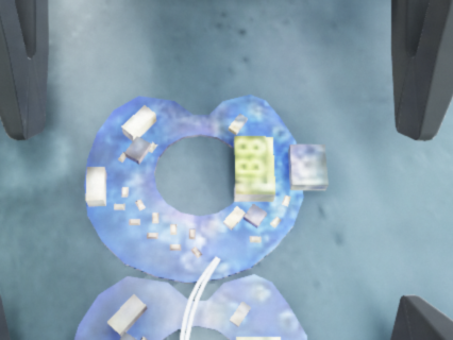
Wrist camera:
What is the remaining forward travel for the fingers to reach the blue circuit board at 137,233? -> 0.9 inches
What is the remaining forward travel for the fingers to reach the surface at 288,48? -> 2.5 inches
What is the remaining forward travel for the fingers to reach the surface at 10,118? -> 0.7 inches
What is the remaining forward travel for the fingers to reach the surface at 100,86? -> 2.2 inches
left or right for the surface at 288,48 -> right
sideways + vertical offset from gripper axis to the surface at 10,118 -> 1.3 inches left, then 1.3 inches up
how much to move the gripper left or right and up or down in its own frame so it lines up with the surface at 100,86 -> 0.9 inches left, then 0.9 inches up
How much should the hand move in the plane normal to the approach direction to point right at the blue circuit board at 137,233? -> 0.5 inches left, then 0.1 inches up
